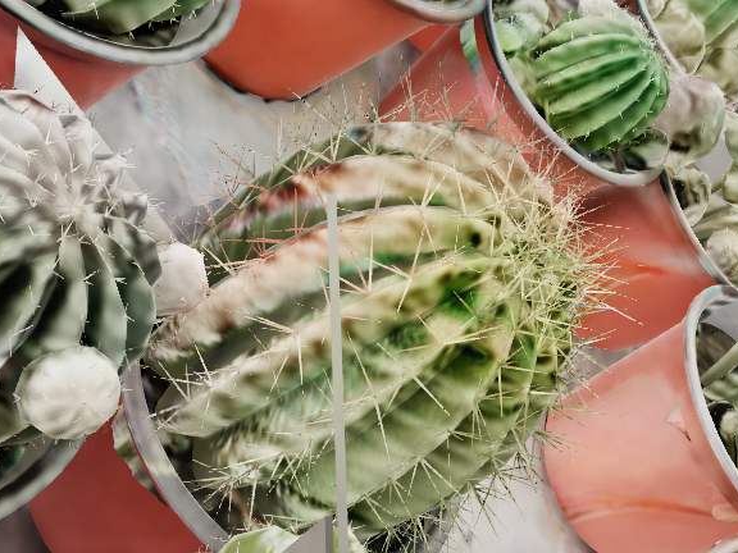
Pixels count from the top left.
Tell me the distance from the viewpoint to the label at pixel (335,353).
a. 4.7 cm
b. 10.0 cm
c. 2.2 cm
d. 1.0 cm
b. 10.0 cm
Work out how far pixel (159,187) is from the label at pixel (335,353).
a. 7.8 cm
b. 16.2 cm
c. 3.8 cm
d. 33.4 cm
d. 33.4 cm
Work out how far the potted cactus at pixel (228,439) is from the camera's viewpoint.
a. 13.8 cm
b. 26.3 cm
b. 26.3 cm
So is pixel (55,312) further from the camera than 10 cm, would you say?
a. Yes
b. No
a. Yes
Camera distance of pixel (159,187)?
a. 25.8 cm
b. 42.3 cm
b. 42.3 cm
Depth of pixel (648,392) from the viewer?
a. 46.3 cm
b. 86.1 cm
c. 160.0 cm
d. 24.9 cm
a. 46.3 cm
